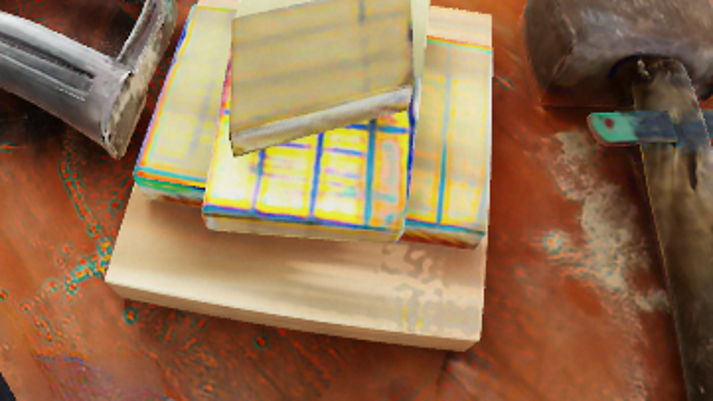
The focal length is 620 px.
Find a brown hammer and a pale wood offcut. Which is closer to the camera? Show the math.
Brown hammer: pixel (660, 60), depth ≈ 21.4 cm
Pale wood offcut: pixel (311, 56), depth ≈ 18.5 cm
Depths: 18.5 < 21.4
Closer to the camera: pale wood offcut
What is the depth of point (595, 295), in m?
0.21
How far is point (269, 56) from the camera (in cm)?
18.6
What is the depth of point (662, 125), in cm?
19.8
